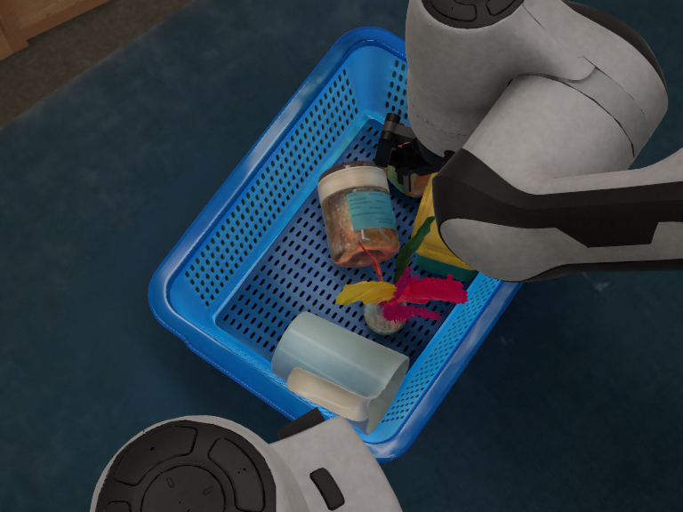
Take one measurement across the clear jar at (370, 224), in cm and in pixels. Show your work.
True span ≈ 6.5 cm
Endpoints: (326, 233), (394, 220)
Span in pixels = √((394 - 326)² + (233 - 220)²) = 69 px
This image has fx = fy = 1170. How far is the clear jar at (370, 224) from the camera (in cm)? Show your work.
Distance = focal length × true span / span in pixels = 1170 × 6.5 / 69 = 110.2 cm
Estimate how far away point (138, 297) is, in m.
1.129
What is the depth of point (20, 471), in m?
1.076
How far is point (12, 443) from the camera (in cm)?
108.4
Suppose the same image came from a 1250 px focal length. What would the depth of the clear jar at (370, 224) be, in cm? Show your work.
Distance = focal length × true span / span in pixels = 1250 × 6.5 / 69 = 117.8 cm
